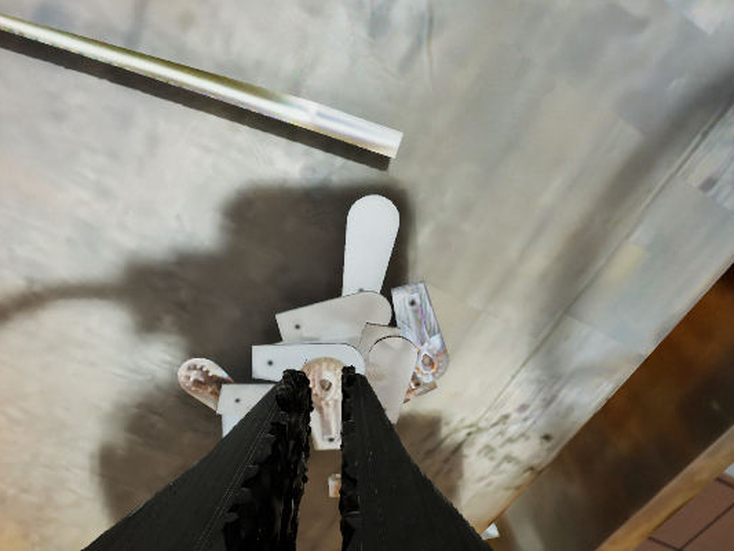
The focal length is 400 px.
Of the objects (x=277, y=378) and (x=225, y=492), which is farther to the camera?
(x=277, y=378)

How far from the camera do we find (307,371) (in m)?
0.084

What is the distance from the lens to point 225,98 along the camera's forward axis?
7.4 centimetres

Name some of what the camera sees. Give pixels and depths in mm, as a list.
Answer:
- long shiny metal strip (311, 110): 76 mm

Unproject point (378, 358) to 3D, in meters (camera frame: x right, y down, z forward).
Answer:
(0.003, 0.020, 0.097)

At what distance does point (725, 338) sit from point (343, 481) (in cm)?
25.6

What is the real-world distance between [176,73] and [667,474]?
0.903 feet

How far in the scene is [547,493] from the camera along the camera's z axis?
0.267 metres

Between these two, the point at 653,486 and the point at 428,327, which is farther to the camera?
the point at 653,486

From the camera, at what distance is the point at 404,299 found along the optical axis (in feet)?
0.326

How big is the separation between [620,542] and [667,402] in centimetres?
8.1

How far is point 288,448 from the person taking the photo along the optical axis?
64mm

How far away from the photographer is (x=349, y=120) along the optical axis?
7.7 centimetres

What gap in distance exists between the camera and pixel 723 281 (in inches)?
9.12

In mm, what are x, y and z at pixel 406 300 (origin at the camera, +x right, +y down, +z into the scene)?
(10, 6, 99)

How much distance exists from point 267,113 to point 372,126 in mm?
20

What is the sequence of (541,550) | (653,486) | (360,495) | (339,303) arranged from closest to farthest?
(360,495)
(339,303)
(653,486)
(541,550)

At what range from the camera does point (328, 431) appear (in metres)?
0.092
